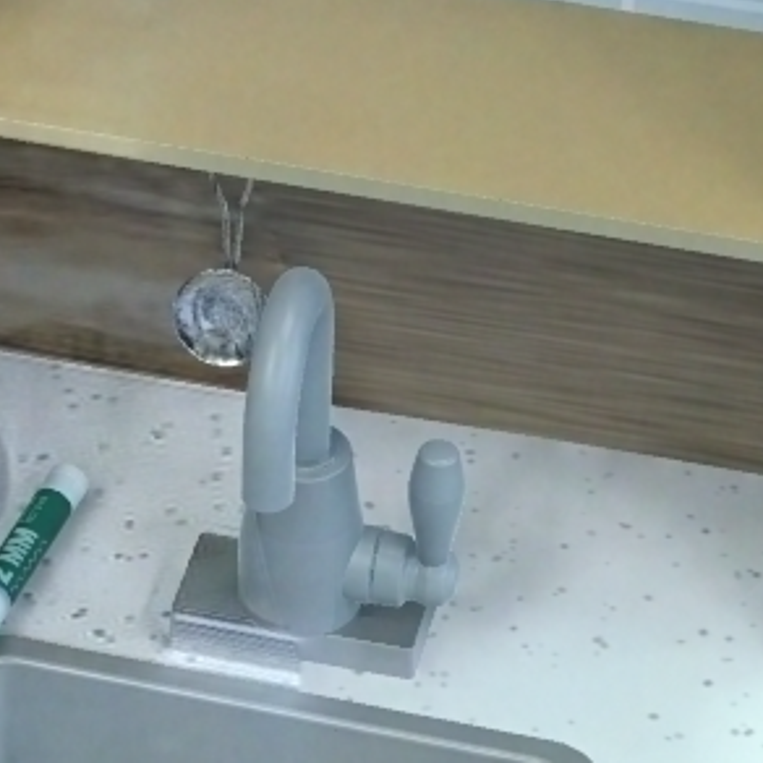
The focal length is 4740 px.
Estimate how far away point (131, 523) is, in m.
1.91
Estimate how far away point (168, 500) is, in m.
1.92
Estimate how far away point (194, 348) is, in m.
1.90
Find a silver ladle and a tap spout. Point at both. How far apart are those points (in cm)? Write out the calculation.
Silver ladle: pixel (210, 296), depth: about 189.5 cm
Tap spout: pixel (291, 346), depth: about 170.5 cm
Offset across the image: about 3.9 cm
Depth offset = 189.5 - 170.5 = 19.0 cm
Straight-line distance = sqrt(offset across the image^2 + depth offset^2) = sqrt(3.9^2 + 19.0^2) = 19.4 cm
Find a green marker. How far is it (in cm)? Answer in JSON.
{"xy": [3, 589], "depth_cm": 184.8}
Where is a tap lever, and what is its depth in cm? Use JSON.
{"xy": [429, 482], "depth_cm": 179.2}
